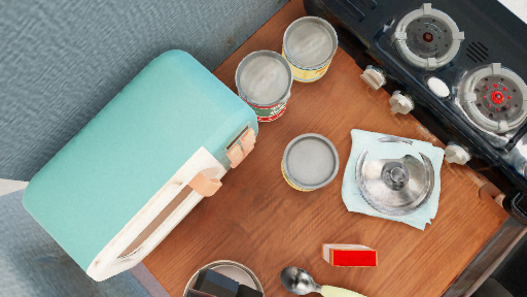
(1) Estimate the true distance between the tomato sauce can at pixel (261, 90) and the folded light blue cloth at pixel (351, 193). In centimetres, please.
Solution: 17.5 centimetres
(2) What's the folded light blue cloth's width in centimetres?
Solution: 12.4 centimetres
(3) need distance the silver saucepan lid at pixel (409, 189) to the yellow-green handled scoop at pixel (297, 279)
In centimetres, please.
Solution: 17.8 centimetres
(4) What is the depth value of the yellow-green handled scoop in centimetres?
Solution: 44.1 centimetres
